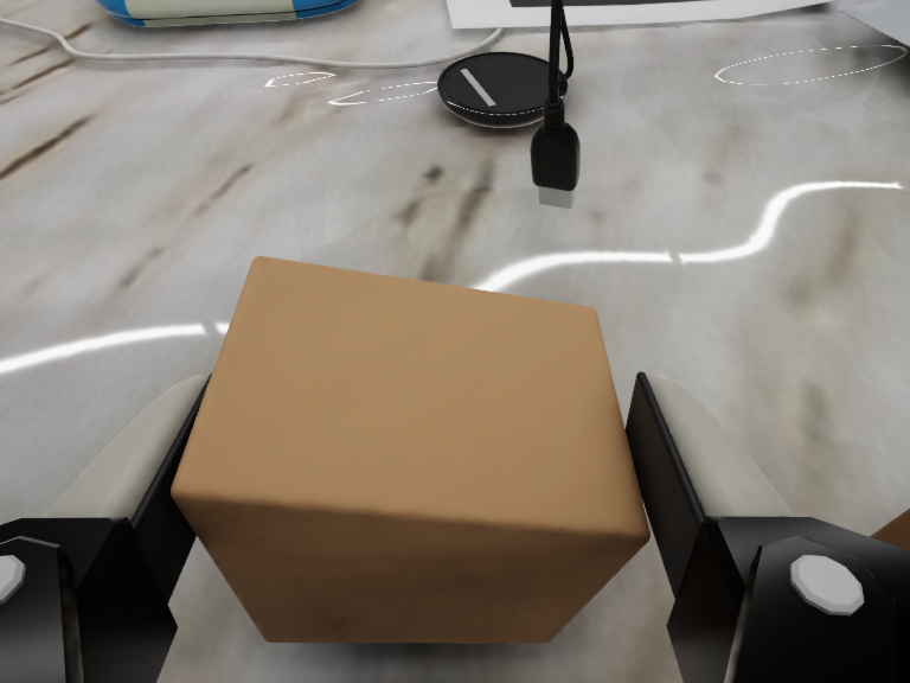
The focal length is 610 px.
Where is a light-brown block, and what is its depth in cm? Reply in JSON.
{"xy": [329, 447], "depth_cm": 9.2}
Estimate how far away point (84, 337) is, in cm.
20.4
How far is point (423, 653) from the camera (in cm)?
13.9
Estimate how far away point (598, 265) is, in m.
0.22
